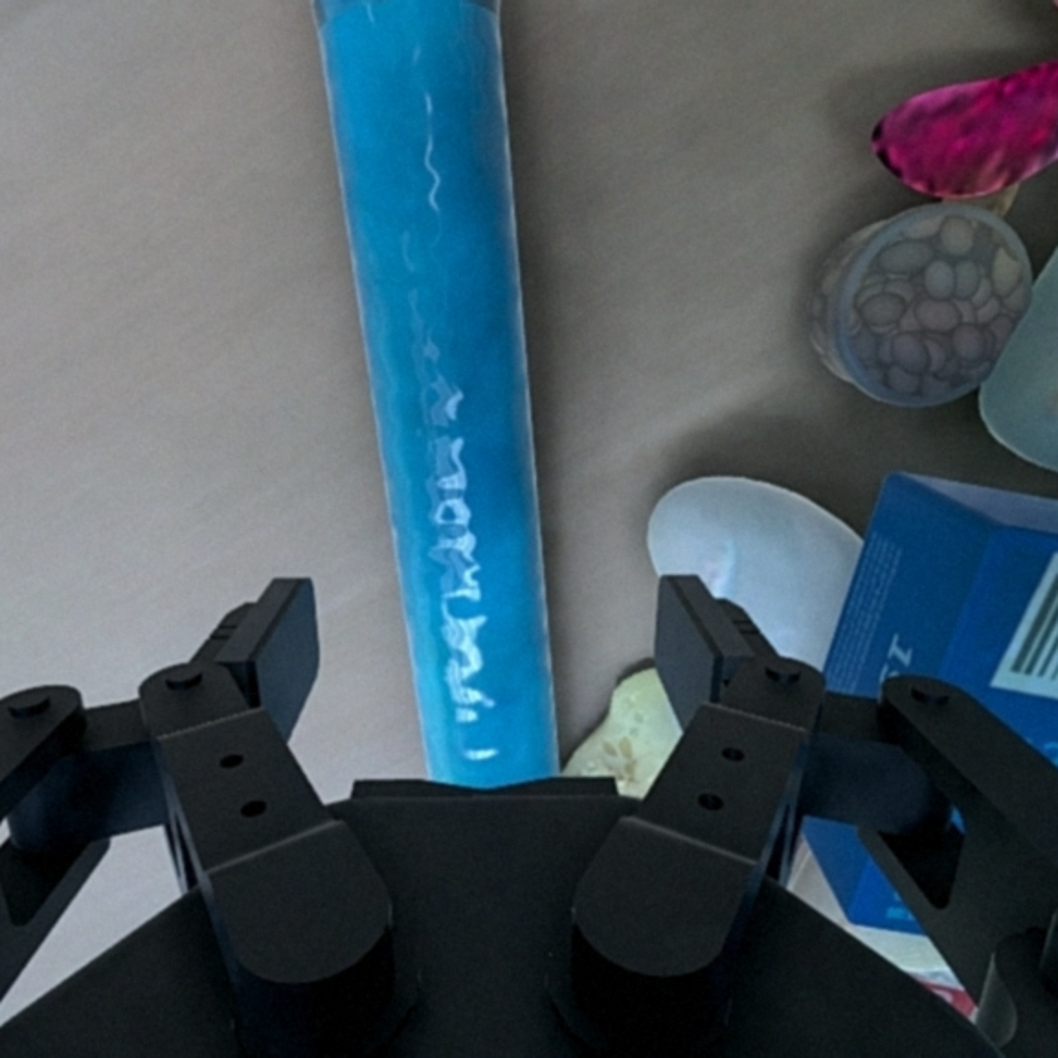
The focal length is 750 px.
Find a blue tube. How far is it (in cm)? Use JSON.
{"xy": [432, 180], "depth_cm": 17.9}
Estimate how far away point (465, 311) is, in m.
0.190
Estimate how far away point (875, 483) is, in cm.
25.4
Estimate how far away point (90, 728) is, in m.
0.104
